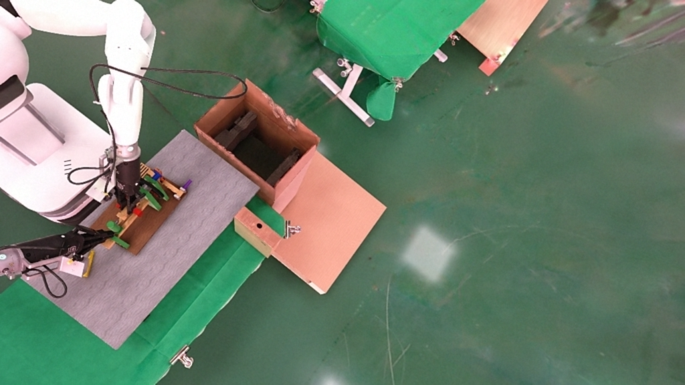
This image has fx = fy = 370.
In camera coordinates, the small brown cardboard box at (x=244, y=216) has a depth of 4.3 ft.
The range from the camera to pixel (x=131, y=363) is 4.3 ft.
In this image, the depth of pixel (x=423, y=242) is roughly 8.1 ft.
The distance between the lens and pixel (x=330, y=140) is 8.3 ft.
